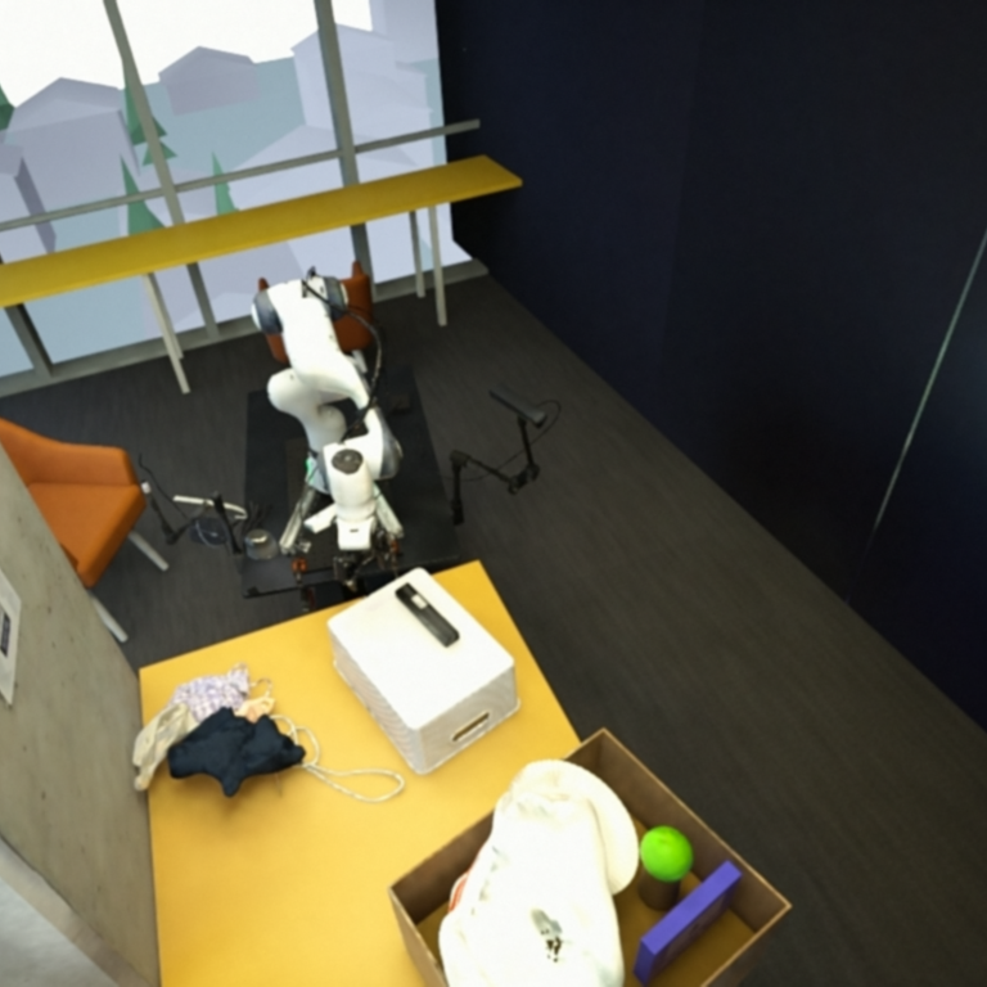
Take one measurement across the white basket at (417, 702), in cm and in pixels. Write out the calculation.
True size ≈ 40.5 cm
Edge pixels: (371, 593), (480, 737)
Size in pixels = √((480 − 371)² + (737 − 593)²) = 181 px
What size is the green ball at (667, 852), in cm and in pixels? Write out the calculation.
True size ≈ 7.7 cm
Edge pixels: (649, 871), (684, 836)
Size in pixels = √((684 − 649)² + (871 − 836)²) = 49 px
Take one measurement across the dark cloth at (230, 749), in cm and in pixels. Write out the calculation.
True size ≈ 23.3 cm
Edge pixels: (172, 778), (277, 726)
Size in pixels = √((277 − 172)² + (778 − 726)²) = 117 px
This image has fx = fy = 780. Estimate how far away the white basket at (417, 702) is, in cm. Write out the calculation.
Distance from the camera = focal length × true size ÷ size in pixels = 780 × 40.5 ÷ 181 = 174.5 cm
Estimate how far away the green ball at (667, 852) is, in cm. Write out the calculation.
Distance from the camera = focal length × true size ÷ size in pixels = 780 × 7.7 ÷ 49 = 122.6 cm
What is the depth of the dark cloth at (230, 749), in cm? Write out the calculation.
Distance from the camera = focal length × true size ÷ size in pixels = 780 × 23.3 ÷ 117 = 155.3 cm
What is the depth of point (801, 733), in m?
2.403
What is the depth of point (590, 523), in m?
3.175
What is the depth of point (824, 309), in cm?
241.8
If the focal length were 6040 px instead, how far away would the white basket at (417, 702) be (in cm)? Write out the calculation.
Distance from the camera = focal length × true size ÷ size in pixels = 6040 × 40.5 ÷ 181 = 1351.5 cm
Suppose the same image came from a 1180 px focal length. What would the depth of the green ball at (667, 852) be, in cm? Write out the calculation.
Distance from the camera = focal length × true size ÷ size in pixels = 1180 × 7.7 ÷ 49 = 185.4 cm
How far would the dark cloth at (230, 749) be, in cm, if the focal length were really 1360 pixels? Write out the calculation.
Distance from the camera = focal length × true size ÷ size in pixels = 1360 × 23.3 ÷ 117 = 270.8 cm
